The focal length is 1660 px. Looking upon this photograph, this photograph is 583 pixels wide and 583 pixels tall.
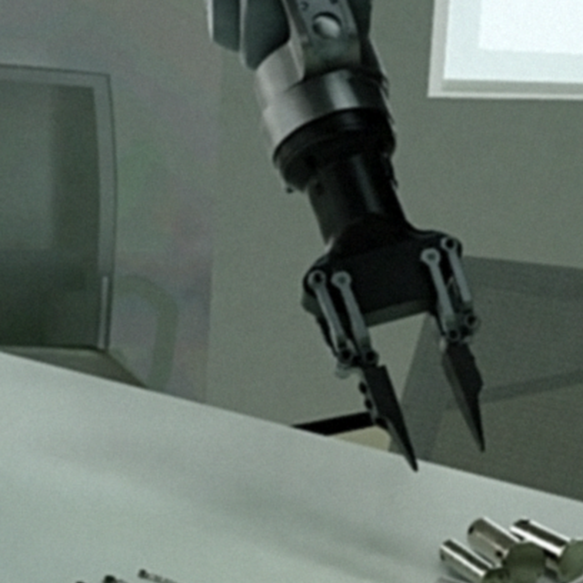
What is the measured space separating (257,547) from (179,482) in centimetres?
14.2

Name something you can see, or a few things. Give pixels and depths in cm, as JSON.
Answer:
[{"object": "silver metal pin", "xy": [462, 563], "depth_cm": 90.9}]

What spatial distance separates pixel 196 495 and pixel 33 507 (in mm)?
107

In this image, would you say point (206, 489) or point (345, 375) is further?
point (206, 489)

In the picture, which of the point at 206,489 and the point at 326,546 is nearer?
the point at 326,546

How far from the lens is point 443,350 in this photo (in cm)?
91.6

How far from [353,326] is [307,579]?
0.141 meters

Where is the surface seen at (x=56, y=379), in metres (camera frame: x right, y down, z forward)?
(-0.194, 0.073, 1.370)

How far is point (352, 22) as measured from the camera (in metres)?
0.931

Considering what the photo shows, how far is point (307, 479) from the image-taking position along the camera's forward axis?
3.627 ft

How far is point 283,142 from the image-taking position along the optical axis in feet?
3.094

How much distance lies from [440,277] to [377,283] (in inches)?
1.37

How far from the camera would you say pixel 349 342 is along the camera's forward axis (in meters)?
0.924

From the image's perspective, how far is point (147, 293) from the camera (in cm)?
263.2

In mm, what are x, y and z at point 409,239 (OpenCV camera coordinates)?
(66, -29, 926)

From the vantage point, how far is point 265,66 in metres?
0.958

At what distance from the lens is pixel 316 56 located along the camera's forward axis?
92.7 cm
